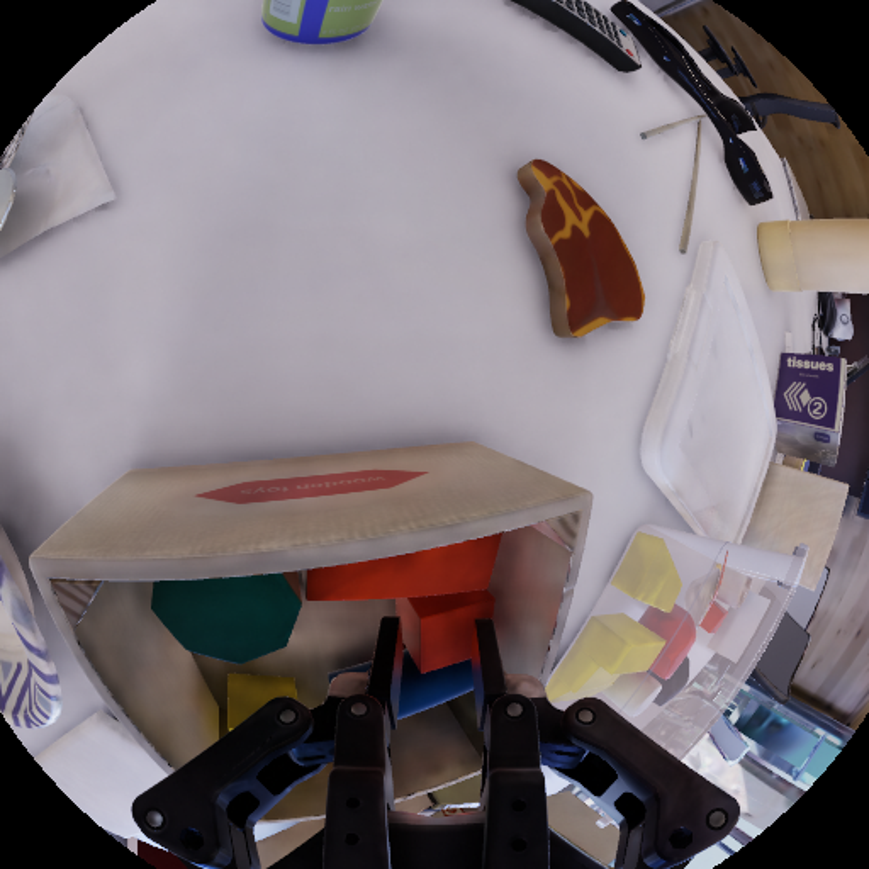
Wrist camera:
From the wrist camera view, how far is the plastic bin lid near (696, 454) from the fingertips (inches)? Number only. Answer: 8.7
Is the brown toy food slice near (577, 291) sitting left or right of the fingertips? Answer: right
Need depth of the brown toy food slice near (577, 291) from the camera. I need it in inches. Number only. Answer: 5.3
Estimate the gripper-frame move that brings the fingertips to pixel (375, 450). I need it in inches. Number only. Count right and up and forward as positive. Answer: (-0.8, 2.6, 0.7)
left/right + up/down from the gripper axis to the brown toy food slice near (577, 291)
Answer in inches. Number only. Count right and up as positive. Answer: (2.4, 5.1)
